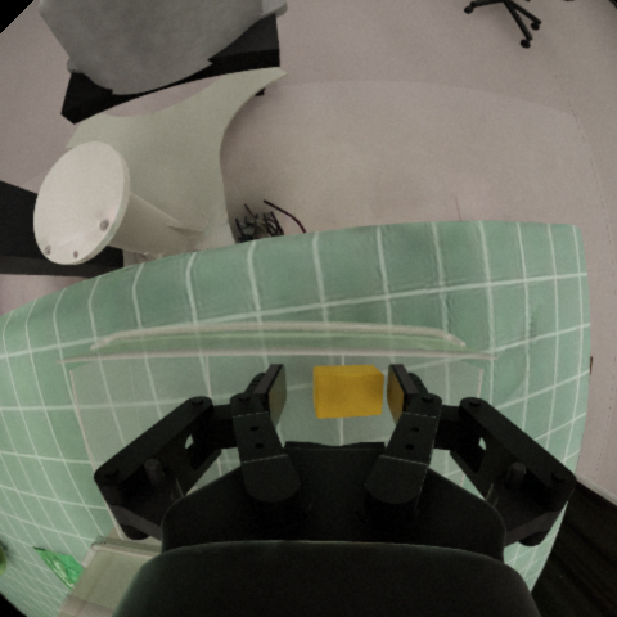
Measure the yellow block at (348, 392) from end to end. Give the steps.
Physical size ≈ 3.6 cm
Endpoints: (313, 392), (382, 392)
Size in pixels = 382 - 313 = 69 px
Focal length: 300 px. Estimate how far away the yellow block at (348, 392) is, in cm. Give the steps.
Depth = focal length * physical size / size in pixels = 300 * 3.6 / 69 = 15.7 cm
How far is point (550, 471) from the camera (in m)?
0.06
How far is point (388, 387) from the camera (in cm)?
15.2
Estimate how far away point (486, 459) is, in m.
0.08
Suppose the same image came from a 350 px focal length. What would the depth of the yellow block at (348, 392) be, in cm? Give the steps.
Depth = focal length * physical size / size in pixels = 350 * 3.6 / 69 = 18.3 cm
